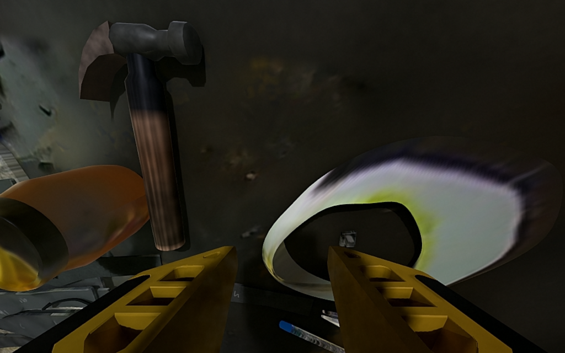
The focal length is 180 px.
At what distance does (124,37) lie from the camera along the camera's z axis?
12.9 cm

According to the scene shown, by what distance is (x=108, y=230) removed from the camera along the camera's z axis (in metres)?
0.141

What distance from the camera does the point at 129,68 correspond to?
139 millimetres

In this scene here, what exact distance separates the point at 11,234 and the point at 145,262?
4.92 inches

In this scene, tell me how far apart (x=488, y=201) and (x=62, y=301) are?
46.3 centimetres

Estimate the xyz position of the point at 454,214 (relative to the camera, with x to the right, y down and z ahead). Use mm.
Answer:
(157, 35, 165)

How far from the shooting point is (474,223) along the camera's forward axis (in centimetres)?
16.8

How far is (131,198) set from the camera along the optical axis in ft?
0.528

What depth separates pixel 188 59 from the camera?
13.6 cm

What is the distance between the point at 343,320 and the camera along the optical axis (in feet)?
0.228

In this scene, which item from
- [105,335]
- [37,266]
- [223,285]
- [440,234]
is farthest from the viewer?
[440,234]

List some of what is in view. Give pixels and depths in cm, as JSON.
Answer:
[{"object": "orange jar", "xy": [88, 220], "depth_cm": 12.8}, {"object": "dark grey strip", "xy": [283, 298], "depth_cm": 21.8}, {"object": "pen", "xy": [293, 329], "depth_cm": 22.9}, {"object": "brown handled hammer", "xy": [118, 49], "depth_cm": 13.4}]

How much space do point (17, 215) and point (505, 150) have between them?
1.167ft

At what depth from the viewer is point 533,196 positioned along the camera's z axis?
0.545 feet

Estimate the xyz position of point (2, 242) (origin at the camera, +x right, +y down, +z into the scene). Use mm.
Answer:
(-168, 40, 108)

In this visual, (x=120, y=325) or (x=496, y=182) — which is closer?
(x=120, y=325)

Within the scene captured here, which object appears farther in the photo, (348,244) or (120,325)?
(348,244)

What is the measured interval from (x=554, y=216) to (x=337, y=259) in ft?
0.840
